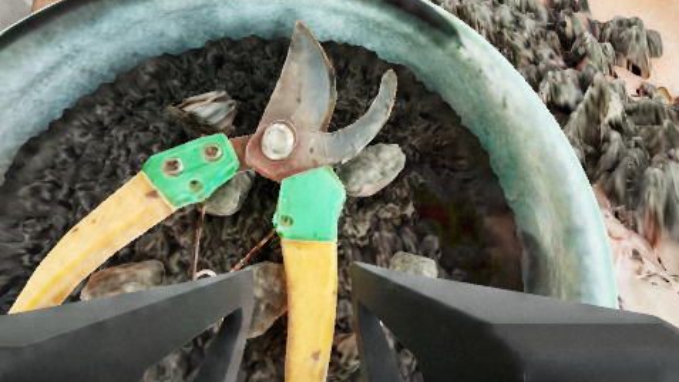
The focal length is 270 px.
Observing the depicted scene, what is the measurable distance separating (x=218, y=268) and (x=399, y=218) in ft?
0.29

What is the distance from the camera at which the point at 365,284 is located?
0.07 meters

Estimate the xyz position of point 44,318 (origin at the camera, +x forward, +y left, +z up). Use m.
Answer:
(0.032, 0.037, -0.016)

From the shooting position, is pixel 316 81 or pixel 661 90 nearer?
pixel 316 81

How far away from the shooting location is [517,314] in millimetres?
29

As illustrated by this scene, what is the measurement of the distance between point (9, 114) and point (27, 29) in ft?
0.14

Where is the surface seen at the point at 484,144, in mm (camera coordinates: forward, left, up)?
(145, -72, 24)

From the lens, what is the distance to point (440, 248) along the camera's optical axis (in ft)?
0.45

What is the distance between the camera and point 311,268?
10.1 centimetres

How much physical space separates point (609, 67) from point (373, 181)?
24.0cm

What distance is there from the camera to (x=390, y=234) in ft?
0.45

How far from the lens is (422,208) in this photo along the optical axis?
0.472 feet

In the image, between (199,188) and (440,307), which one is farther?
(199,188)

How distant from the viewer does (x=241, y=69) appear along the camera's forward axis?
0.16 meters

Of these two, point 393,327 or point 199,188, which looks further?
point 199,188

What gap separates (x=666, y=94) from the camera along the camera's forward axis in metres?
0.23

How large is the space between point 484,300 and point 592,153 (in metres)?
0.23

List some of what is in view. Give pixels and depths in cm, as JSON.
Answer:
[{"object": "pruning shears", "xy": [319, 193], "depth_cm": 10.6}]
